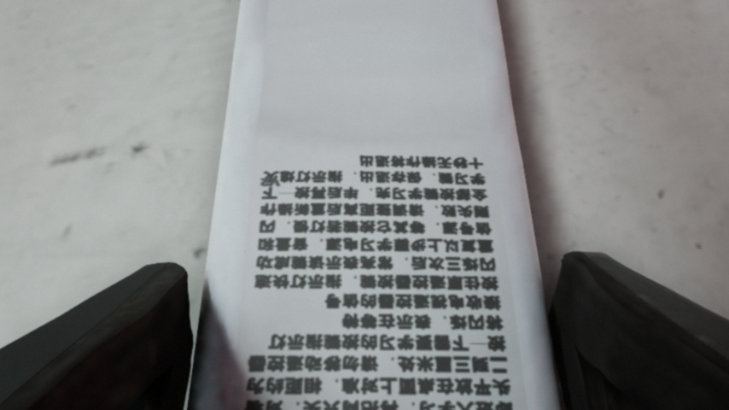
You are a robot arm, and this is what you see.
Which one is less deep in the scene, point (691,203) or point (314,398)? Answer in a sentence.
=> Between point (314,398) and point (691,203), the nearer to the camera turns out to be point (314,398).
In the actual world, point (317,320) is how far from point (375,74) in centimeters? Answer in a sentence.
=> The distance separating point (317,320) and point (375,74) is roughly 4.3 centimetres.
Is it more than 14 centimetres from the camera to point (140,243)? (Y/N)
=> N
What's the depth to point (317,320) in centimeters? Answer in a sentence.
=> Measured from the camera, point (317,320) is 7.5 centimetres away.
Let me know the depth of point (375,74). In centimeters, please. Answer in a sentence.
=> From the lens, point (375,74) is about 9.7 centimetres away.
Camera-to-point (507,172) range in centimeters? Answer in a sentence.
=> Seen from the camera, point (507,172) lies at a depth of 8.7 centimetres.
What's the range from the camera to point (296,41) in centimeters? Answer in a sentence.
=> The camera is separated from point (296,41) by 9.7 centimetres.
